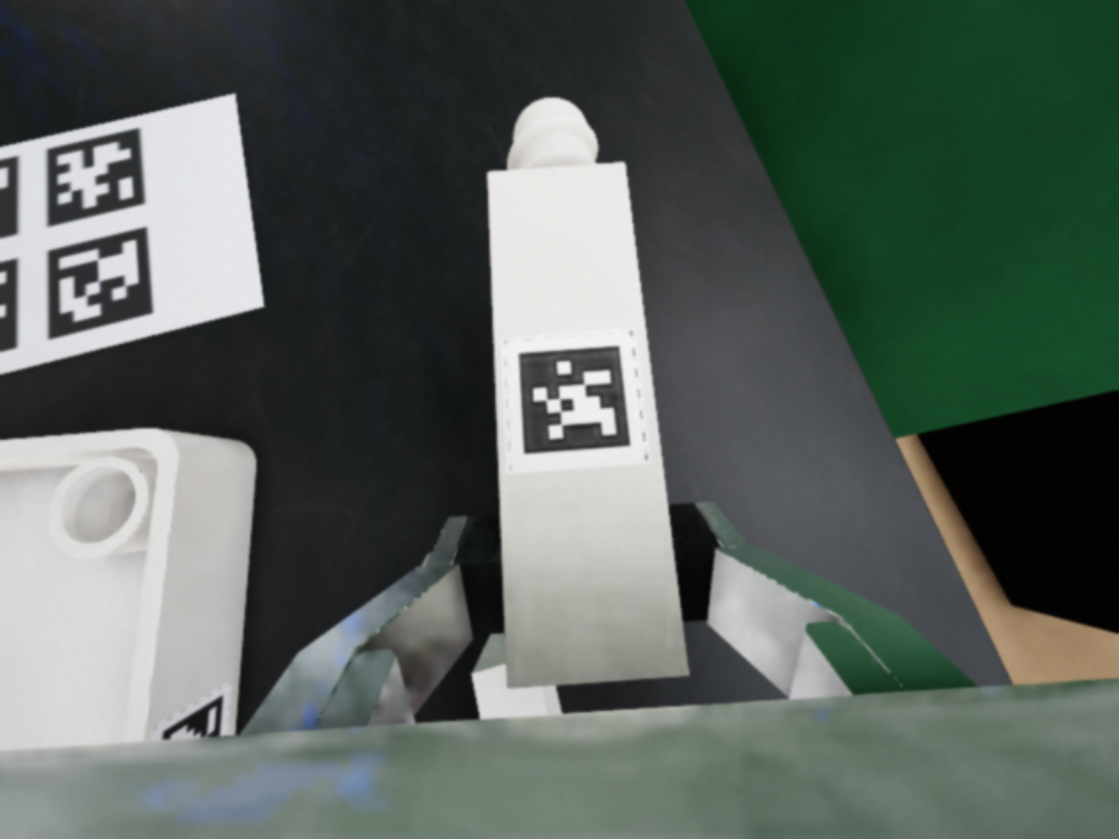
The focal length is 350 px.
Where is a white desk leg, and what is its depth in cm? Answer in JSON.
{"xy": [580, 565], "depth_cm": 6.1}
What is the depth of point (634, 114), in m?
0.18
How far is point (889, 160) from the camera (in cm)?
38.5
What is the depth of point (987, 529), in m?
0.80
